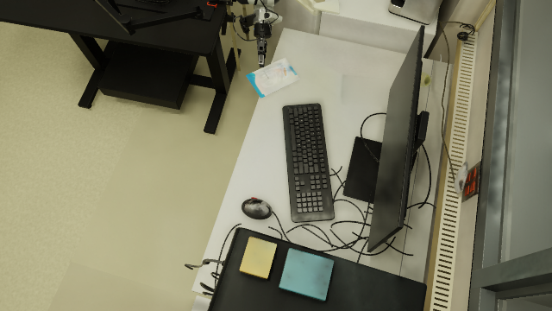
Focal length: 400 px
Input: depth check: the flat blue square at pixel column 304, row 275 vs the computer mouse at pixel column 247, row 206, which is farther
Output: computer mouse
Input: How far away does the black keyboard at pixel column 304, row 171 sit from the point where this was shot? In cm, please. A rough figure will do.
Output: 150
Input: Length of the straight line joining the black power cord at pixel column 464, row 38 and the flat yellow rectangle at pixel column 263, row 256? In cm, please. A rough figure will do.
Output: 123
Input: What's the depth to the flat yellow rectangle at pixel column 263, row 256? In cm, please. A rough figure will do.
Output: 90
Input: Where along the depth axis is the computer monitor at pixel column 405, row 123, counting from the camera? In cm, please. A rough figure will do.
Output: 107
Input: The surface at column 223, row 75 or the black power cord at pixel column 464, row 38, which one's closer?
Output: black power cord at pixel column 464, row 38
